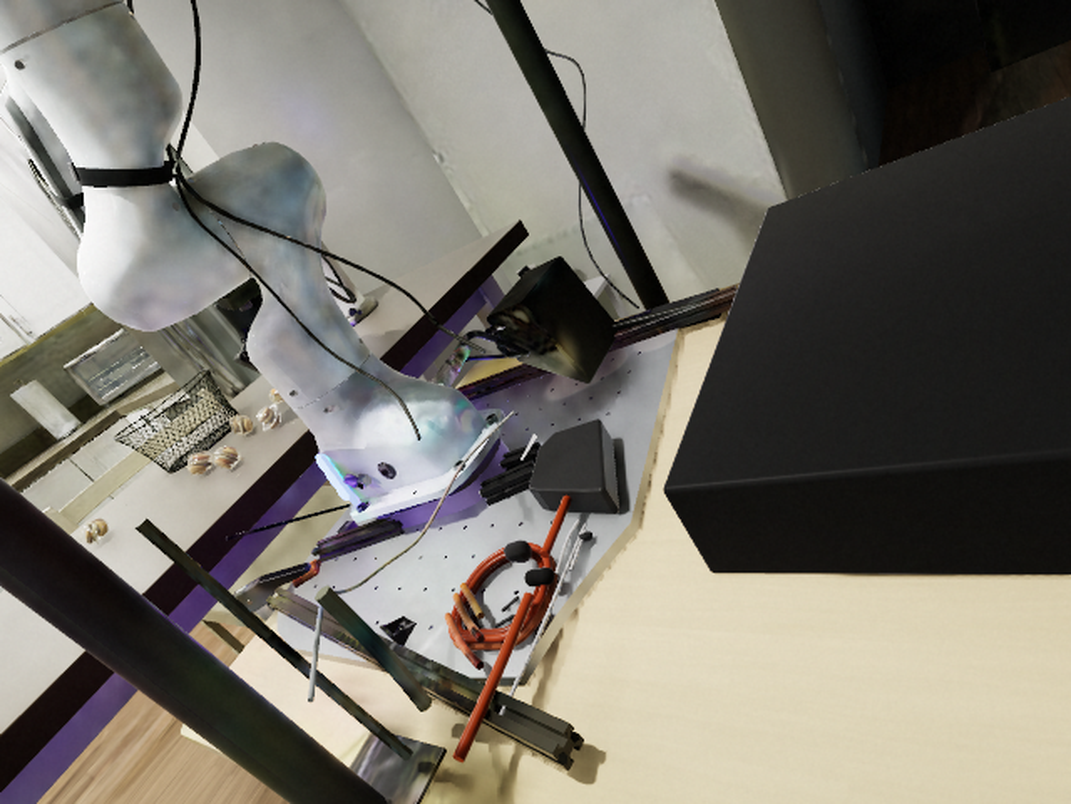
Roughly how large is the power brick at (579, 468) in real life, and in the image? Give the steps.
True size ≈ 8.2 cm
Edges: (532, 473), (615, 465)
Size in pixels = √((615 − 532)² + (473 − 465)²) = 83 px
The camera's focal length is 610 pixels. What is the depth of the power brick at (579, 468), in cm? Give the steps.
Distance = focal length × true size / size in pixels = 610 × 8.2 / 83 = 60.3 cm
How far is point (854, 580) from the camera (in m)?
0.382
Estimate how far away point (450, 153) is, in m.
1.987
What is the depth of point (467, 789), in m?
0.407
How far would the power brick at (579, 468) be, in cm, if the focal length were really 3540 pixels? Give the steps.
Distance = focal length × true size / size in pixels = 3540 × 8.2 / 83 = 349.7 cm
